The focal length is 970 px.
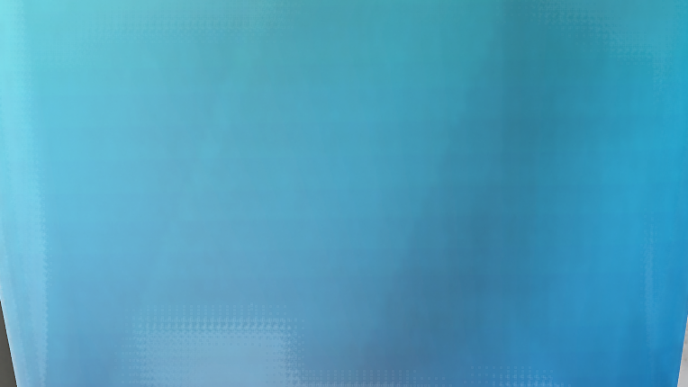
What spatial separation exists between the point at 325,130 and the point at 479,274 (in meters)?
0.022

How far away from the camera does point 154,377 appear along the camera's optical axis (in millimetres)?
104

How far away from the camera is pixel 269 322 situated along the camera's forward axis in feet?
0.331

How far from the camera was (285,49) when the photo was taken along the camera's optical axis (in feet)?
0.291

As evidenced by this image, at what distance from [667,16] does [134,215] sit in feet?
0.175

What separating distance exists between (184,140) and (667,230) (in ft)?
0.158

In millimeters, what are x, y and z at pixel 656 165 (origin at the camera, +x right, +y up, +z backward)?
(30, 3, -94)

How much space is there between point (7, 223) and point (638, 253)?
0.063 metres

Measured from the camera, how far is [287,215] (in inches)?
3.77

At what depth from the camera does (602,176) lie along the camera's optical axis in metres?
0.094

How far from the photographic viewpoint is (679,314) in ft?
0.334

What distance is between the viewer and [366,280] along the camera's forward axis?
0.099m

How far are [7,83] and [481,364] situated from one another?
0.181ft

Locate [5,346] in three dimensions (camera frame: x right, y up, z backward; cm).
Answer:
(-5.2, -2.4, -15.0)

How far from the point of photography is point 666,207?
96mm

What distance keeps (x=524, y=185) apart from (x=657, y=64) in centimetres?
1.7

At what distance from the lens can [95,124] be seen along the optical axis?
0.301 ft

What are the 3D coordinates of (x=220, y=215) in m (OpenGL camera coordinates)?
(-0.012, -0.002, -0.096)
